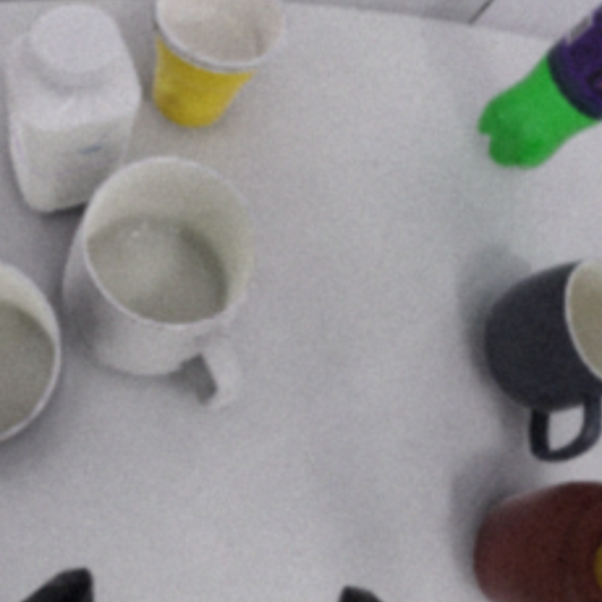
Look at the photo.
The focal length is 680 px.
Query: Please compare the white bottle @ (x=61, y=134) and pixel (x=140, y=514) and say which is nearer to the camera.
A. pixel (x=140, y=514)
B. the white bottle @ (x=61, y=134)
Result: B
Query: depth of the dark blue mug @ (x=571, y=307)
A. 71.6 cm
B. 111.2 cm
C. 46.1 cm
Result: C
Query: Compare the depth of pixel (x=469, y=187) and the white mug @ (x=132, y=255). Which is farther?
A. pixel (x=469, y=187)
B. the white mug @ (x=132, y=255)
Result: A
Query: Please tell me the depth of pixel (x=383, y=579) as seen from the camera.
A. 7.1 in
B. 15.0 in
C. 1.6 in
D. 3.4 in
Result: B
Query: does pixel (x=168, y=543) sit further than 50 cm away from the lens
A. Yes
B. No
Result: B
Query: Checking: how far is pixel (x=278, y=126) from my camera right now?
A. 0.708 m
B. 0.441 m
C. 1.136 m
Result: B
